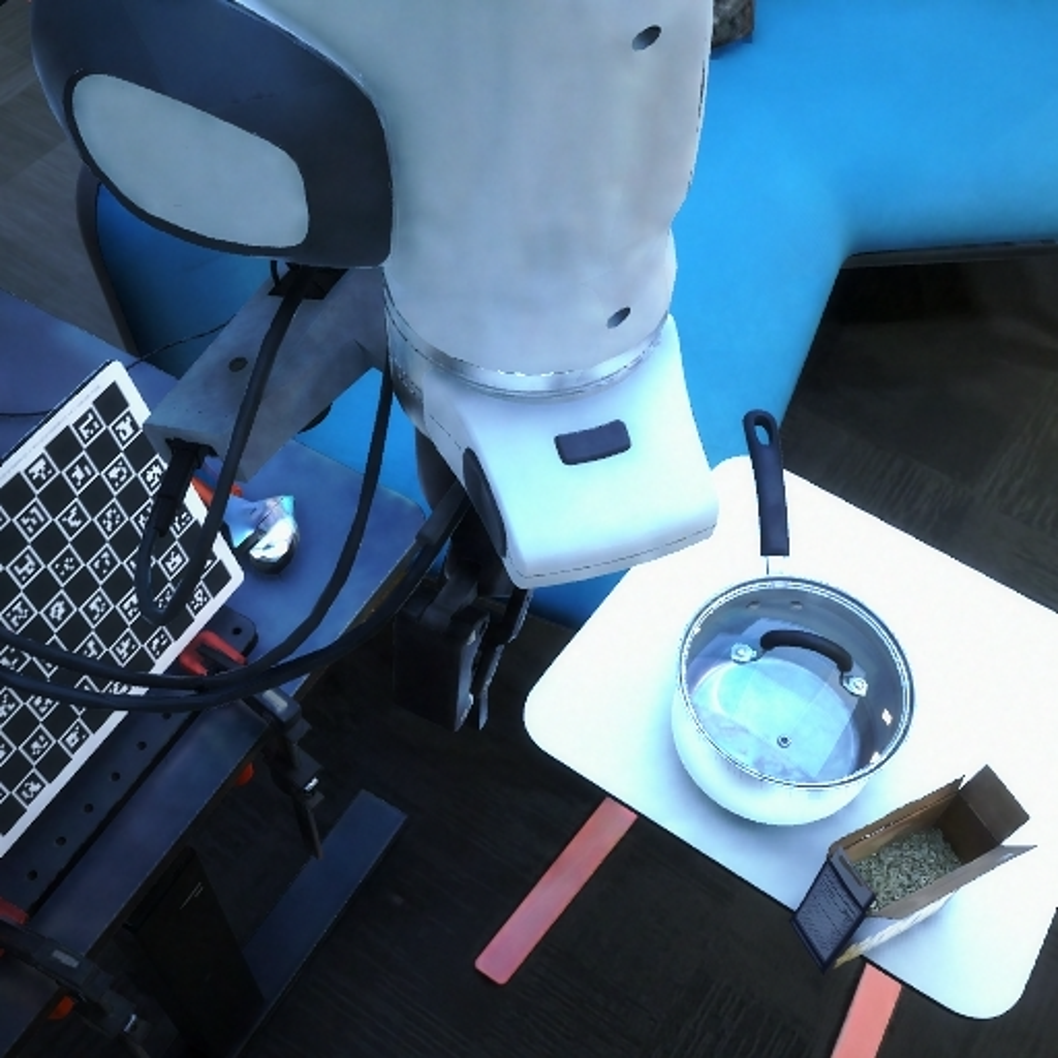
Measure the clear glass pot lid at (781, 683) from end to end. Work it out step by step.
Physical span ≈ 16.8 cm
Edges: (681, 683), (908, 683)
Span in pixels = 908 − 681 = 227 px
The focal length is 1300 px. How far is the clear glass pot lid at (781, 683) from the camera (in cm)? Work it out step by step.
Distance from the camera = focal length × physical span / span in pixels = 1300 × 16.8 / 227 = 96.2 cm
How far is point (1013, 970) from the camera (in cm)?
93.9
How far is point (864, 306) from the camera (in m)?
2.180
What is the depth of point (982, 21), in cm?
187.2
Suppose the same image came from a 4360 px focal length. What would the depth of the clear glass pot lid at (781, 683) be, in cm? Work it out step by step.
Distance from the camera = focal length × physical span / span in pixels = 4360 × 16.8 / 227 = 322.7 cm
